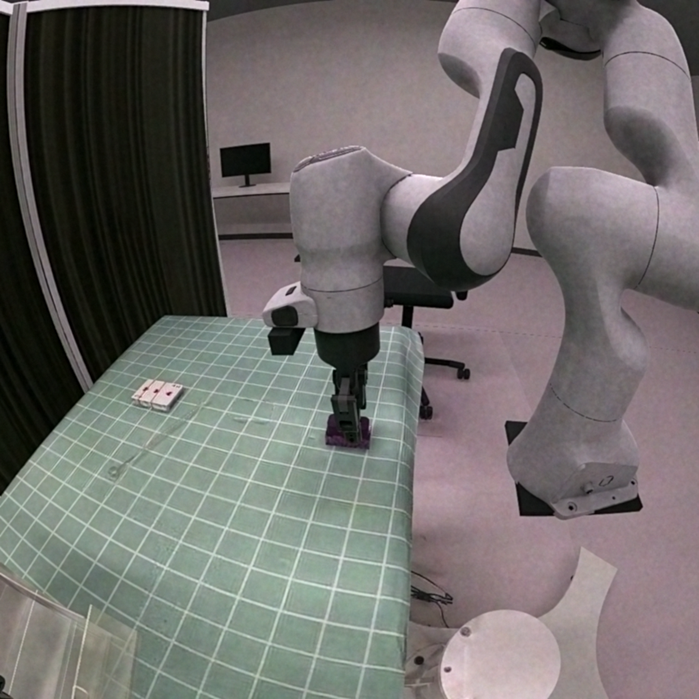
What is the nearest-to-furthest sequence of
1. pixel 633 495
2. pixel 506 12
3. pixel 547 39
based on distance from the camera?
pixel 506 12
pixel 547 39
pixel 633 495

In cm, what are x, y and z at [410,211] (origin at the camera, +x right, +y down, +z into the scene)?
(5.2, -11.8, 28.1)

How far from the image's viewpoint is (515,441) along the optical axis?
1.474ft

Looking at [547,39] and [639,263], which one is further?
[547,39]

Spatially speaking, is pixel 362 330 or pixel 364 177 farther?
pixel 362 330

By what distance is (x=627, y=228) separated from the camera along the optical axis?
22.2cm

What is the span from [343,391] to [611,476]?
0.371 meters

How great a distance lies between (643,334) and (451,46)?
1.213 ft

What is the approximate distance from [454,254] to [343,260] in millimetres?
105

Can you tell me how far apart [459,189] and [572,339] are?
0.662ft

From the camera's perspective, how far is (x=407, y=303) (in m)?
1.513

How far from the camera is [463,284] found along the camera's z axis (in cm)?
28.3

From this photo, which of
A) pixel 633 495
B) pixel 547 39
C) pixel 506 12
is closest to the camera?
pixel 506 12

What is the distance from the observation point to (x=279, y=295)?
1.263ft

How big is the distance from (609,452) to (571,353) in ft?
0.477

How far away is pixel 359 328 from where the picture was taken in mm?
353

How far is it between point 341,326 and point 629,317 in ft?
1.029

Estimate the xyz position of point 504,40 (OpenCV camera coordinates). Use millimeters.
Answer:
(154, -306, 226)

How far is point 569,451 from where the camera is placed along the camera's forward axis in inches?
13.48

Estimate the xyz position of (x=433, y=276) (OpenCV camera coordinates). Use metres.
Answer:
(0.071, -0.061, 0.283)

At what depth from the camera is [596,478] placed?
34.9 cm

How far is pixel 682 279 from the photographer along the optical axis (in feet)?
0.679
